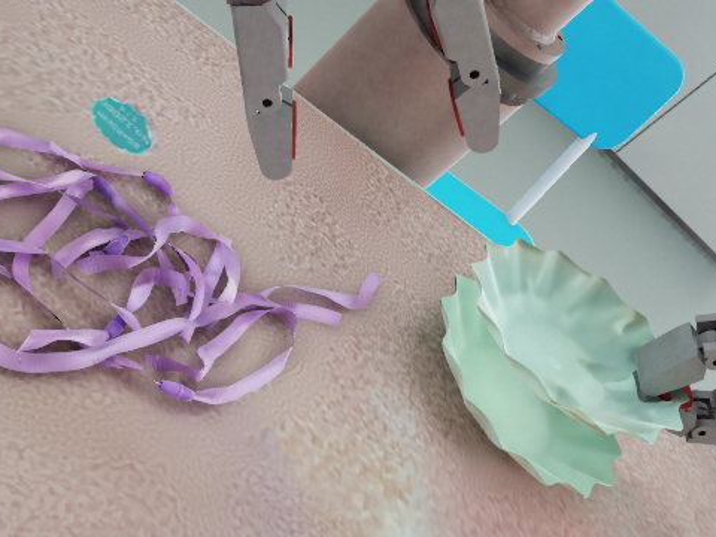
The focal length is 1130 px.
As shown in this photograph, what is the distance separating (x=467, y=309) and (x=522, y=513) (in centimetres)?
16.4

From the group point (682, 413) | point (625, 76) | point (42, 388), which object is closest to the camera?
point (42, 388)

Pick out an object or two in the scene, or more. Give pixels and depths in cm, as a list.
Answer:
- pale green fluted dish (566,325): 88.3 cm

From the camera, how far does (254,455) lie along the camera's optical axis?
2.144 ft

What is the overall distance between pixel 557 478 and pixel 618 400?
0.081 metres

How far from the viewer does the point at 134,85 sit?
0.783m

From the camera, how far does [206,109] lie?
0.826 meters

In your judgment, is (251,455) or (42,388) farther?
(251,455)

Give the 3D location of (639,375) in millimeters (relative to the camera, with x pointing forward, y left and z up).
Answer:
(834, -208, -79)

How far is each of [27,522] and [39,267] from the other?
155 millimetres

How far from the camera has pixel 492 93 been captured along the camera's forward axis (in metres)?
0.655

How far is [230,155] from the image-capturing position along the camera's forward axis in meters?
0.812

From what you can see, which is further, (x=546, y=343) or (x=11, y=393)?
(x=546, y=343)

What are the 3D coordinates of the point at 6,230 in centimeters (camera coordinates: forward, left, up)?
(62.5, 19.4, 2.1)

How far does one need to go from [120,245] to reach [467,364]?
312 millimetres

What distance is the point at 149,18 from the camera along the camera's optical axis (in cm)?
84.5

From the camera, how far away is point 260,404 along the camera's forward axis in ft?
2.236

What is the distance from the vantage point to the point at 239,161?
2.676 feet
